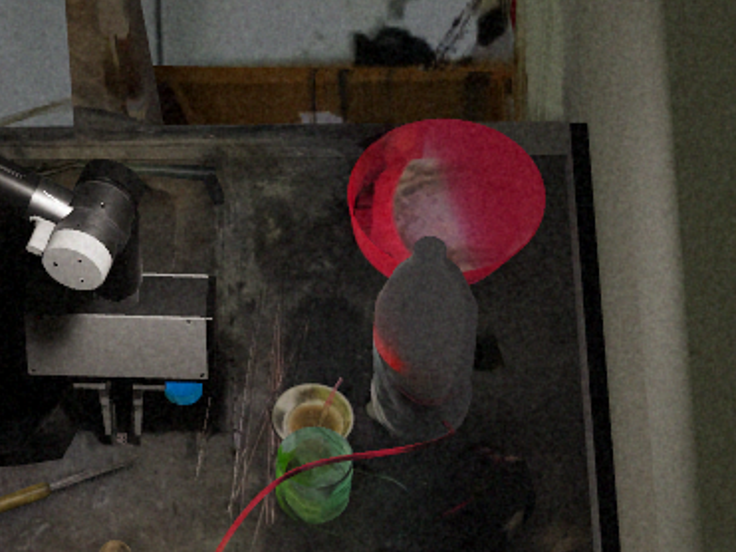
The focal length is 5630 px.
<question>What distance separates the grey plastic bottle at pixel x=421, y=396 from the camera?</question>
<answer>14.7 feet</answer>
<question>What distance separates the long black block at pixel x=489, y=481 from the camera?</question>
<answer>14.7 feet</answer>
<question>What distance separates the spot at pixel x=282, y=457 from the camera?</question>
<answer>14.7 feet</answer>
